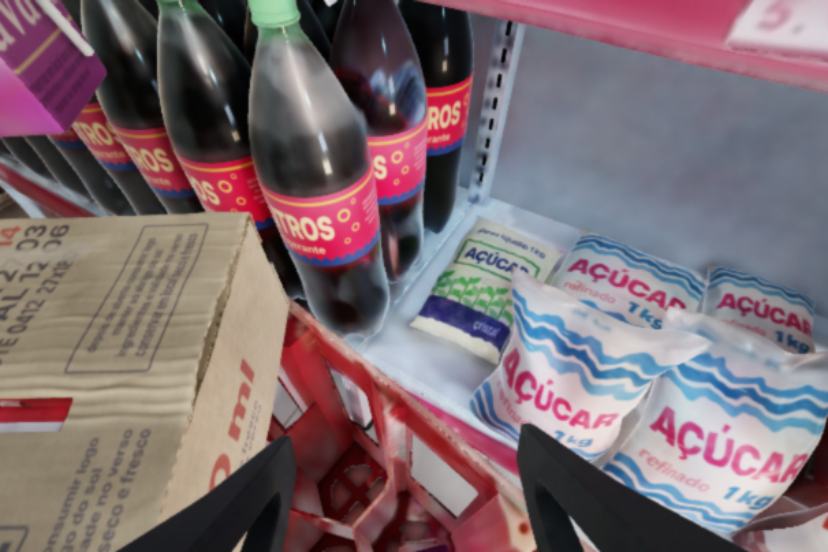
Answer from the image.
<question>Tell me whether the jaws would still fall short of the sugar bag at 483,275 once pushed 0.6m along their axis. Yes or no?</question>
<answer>No.</answer>
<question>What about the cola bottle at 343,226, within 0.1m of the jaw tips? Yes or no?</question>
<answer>No.</answer>
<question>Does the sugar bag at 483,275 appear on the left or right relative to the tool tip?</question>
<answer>The lateral correction needed for the sugar bag at 483,275 is to the right.</answer>
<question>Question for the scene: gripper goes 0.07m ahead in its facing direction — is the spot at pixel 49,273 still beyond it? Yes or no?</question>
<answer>Yes.</answer>
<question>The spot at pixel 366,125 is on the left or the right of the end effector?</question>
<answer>The lateral correction needed for the spot at pixel 366,125 is to the left.</answer>
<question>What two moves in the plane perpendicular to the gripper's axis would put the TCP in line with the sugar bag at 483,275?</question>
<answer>In gripper coordinates, pointing the fingers straight at the sugar bag at 483,275 calls for a shift of 0.106m right and 0.080m down.</answer>
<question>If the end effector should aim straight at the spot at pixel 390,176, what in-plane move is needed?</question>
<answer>In the plane at right angles to the fingers, the tool must move to align with the spot at pixel 390,176 by 0.010m left and 0.041m up.</answer>
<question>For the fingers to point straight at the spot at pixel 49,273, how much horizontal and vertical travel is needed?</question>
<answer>Relative to where the gripper currently aims, the spot at pixel 49,273 lies 0.201m left and 0.009m up.</answer>
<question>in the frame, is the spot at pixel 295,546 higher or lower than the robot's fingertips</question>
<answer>In the frame, the spot at pixel 295,546 appears lower than the robot's fingertips.</answer>
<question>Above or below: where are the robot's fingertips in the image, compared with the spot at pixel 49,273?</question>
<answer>The robot's fingertips appear below the spot at pixel 49,273 in the image.</answer>
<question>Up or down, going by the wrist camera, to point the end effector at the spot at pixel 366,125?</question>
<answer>In the camera picture, the jaws need to travel toward the spot at pixel 366,125 by going up.</answer>
